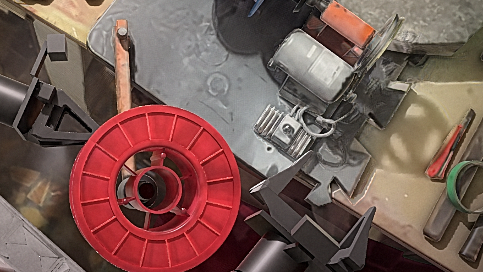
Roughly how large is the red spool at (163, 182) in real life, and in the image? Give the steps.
Actual size ≈ 19.7 cm
Edges: (96, 251), (216, 130)
Size in the image = sqrt((216 - 96)^2 + (251 - 130)^2) = 170 px
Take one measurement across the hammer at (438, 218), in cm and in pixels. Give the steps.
Actual size ≈ 7.1 cm
Edges: (428, 238), (449, 200)
Size in the image = sqrt((449 - 428)^2 + (238 - 200)^2) = 43 px
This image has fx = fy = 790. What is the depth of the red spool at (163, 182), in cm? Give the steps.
Depth = focal length * actual size / size in the image = 790 * 19.7 / 170 = 91.5 cm
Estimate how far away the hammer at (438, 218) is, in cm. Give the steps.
Depth = focal length * actual size / size in the image = 790 * 7.1 / 43 = 130.4 cm
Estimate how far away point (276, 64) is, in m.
1.216
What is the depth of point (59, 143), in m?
1.005
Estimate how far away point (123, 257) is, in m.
0.901
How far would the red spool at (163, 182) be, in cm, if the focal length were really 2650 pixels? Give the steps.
Depth = focal length * actual size / size in the image = 2650 * 19.7 / 170 = 307.1 cm
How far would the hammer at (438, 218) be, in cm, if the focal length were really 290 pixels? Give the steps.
Depth = focal length * actual size / size in the image = 290 * 7.1 / 43 = 47.9 cm
